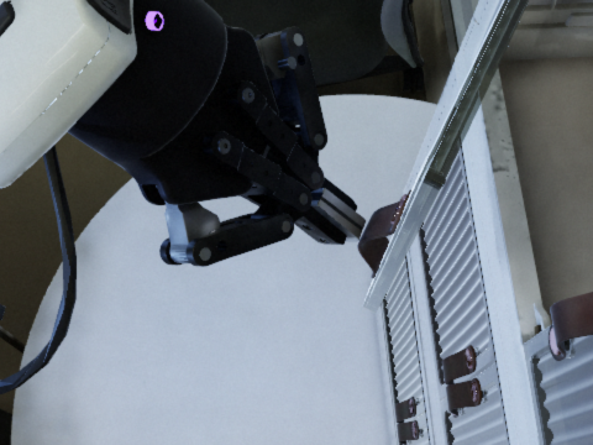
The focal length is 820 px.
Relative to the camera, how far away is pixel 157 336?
1.080 metres

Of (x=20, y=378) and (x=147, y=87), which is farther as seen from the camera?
(x=20, y=378)

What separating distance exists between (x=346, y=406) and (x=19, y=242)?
1.086m

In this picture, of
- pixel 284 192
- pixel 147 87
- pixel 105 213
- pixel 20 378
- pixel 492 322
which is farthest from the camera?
pixel 105 213

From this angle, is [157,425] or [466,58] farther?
[157,425]

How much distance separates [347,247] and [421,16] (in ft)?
3.495

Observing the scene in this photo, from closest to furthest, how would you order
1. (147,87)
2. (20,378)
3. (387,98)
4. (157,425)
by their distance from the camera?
(147,87), (20,378), (157,425), (387,98)

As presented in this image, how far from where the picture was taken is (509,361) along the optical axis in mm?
529

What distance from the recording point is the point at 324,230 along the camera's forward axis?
39.6 centimetres

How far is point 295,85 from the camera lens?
376 mm

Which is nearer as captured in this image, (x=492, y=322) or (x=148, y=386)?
(x=492, y=322)

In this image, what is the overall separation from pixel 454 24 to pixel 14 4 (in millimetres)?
1662

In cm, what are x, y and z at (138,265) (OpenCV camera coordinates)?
(-21.4, 5.8, 111.3)

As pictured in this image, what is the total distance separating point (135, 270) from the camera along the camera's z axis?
3.643ft

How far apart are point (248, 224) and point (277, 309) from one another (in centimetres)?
75.2

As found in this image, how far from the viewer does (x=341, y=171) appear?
117.2 cm

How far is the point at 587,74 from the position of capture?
0.612m

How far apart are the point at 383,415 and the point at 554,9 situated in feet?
2.074

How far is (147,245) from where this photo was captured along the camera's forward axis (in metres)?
1.123

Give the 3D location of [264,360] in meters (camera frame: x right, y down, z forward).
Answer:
(-0.041, 0.181, 1.075)

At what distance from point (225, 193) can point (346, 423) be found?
2.485ft

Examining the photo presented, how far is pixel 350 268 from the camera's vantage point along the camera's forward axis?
1122 mm

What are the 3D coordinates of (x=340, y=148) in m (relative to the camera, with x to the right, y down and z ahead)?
(0.063, -0.106, 1.184)
